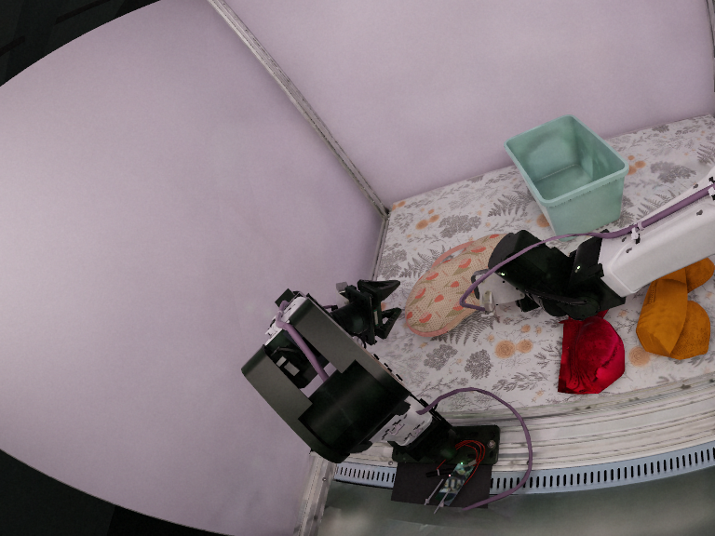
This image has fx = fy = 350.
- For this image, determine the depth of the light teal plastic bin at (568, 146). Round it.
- 76cm
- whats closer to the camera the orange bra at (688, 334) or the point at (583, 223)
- the orange bra at (688, 334)
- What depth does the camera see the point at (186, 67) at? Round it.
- 62cm
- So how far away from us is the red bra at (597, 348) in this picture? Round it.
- 46cm
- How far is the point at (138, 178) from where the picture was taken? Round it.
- 51cm
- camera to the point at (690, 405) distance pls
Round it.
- 33cm
